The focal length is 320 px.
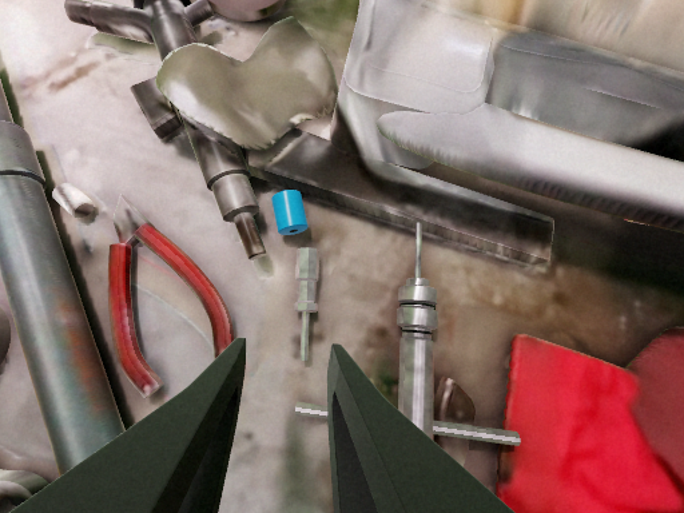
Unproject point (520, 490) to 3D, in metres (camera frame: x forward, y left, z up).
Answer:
(0.161, -0.082, -0.110)

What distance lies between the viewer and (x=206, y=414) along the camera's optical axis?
5.9cm

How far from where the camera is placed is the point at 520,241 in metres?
0.190

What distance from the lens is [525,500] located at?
0.524 feet

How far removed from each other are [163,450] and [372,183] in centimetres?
15.8

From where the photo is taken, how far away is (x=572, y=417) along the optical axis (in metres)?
0.173

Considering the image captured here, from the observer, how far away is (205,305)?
0.154 metres

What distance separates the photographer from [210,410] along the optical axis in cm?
6.1

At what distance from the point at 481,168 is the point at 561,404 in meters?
0.125

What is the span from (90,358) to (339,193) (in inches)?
5.66

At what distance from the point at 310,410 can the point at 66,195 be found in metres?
0.166

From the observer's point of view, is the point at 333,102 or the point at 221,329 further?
the point at 333,102

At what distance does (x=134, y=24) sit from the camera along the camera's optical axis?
0.164 meters

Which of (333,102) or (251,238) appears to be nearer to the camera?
(251,238)

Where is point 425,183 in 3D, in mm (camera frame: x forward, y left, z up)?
(187, -46, 42)

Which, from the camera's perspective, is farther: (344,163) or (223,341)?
(344,163)

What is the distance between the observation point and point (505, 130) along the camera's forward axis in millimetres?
145
